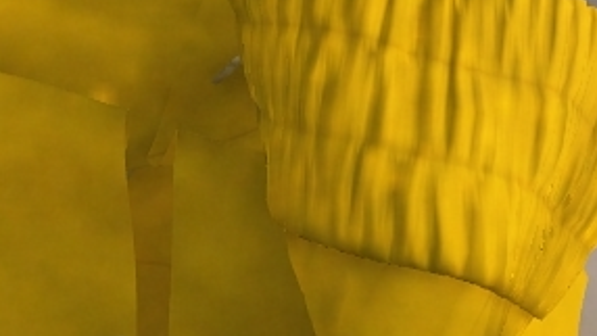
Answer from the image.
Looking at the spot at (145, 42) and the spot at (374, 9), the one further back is the spot at (145, 42).
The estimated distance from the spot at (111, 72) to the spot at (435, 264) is nineteen centimetres.
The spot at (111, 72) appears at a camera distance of twenty-eight centimetres.
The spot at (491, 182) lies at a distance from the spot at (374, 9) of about three centimetres.
